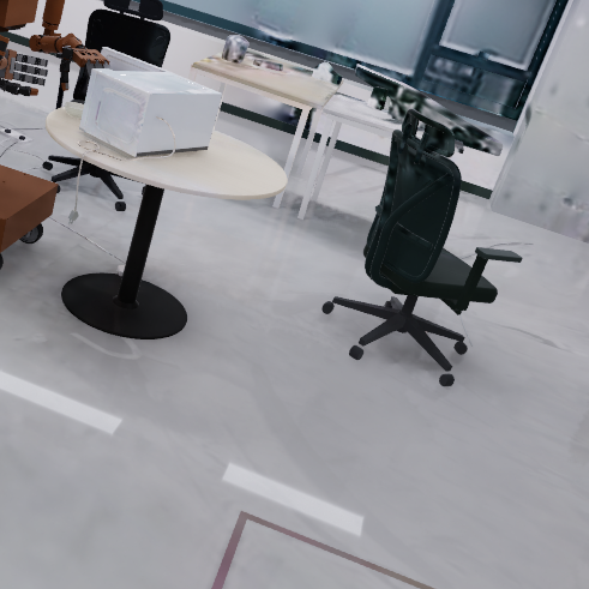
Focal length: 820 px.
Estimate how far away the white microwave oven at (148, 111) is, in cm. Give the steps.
Real size ≈ 53.9 cm
Endpoints: (87, 88), (211, 136)
Size in the image = √((211 − 87)² + (136 − 88)²) = 133 px
Depth = focal length × real size / size in the image = 820 × 53.9 / 133 = 332.3 cm
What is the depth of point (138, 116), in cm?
296.9
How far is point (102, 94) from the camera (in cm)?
305.8
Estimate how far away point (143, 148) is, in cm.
302.2
